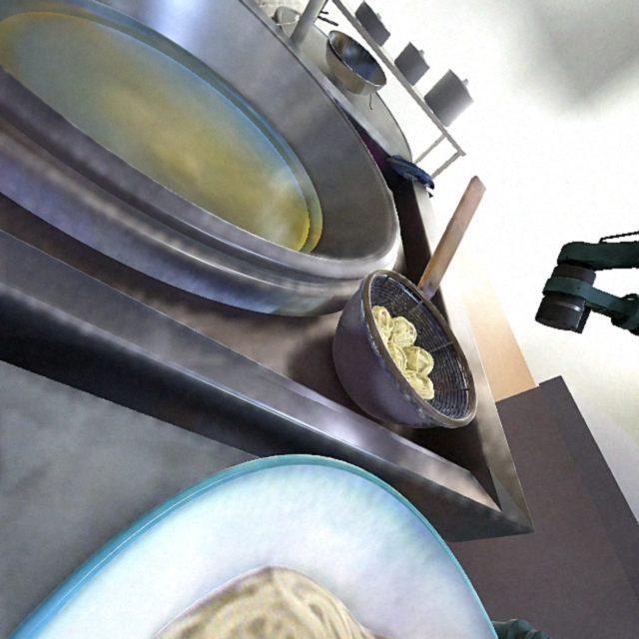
Measured in 3D, the distance from the dark blue cloth @ x=416, y=173 to the white bowl @ x=350, y=523 is 901 mm.
Relative to the camera, the metal scoop @ x=352, y=60 sits at a depth of 1083 mm.
Relative to the camera, the point at x=205, y=32 sits at a depth of 631 mm.
